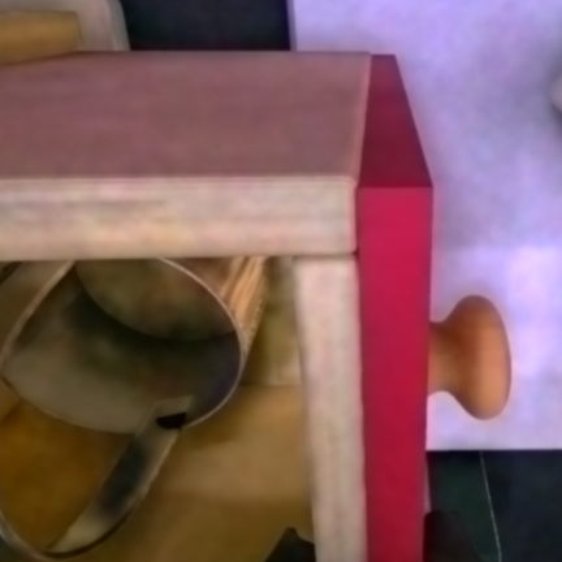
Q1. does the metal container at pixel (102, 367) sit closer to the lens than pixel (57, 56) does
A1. no

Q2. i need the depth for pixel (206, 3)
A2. around 117 millimeters

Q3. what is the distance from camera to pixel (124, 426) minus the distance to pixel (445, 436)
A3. around -34 millimeters

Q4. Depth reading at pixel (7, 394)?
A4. around 183 millimeters

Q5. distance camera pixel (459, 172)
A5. around 121 millimeters

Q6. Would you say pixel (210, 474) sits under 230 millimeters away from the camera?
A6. yes

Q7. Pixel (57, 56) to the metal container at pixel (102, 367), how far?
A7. around 84 millimeters

